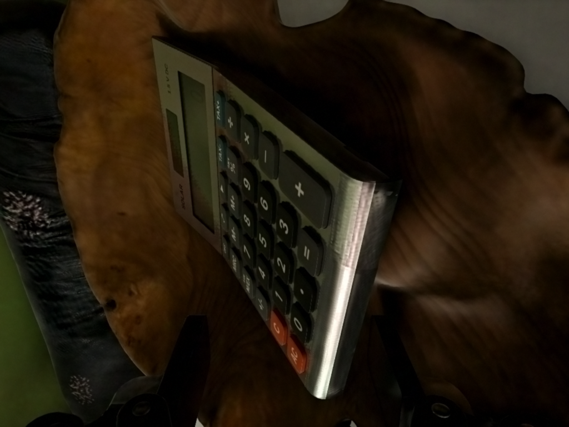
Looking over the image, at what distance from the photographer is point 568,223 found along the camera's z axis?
8.2cm

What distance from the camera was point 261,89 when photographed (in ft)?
0.450

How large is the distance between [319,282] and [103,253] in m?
0.193

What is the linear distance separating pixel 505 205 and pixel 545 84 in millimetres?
54

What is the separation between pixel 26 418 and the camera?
90.3cm

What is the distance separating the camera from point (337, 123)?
0.132 m

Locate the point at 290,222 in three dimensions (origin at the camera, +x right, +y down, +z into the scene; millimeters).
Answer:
(2, 3, 125)

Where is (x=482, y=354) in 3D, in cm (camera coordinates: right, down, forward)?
(5.9, 4.2, 11.8)

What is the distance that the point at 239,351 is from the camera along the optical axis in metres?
0.207

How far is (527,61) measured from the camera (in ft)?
0.385

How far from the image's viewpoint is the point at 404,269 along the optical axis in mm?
106

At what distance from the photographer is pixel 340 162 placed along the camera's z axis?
0.099 m

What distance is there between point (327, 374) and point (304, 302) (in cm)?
3.2

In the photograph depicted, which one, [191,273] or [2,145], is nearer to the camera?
[191,273]

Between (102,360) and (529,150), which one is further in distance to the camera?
(102,360)

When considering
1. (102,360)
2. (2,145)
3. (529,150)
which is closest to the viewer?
(529,150)

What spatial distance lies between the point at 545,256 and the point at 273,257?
0.087 meters
